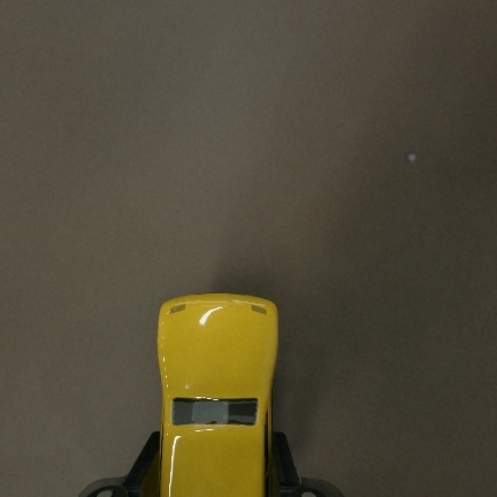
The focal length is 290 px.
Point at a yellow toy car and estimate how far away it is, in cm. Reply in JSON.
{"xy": [215, 441], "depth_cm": 9.0}
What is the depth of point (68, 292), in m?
0.168
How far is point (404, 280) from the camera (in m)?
0.166
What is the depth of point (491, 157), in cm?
17.5
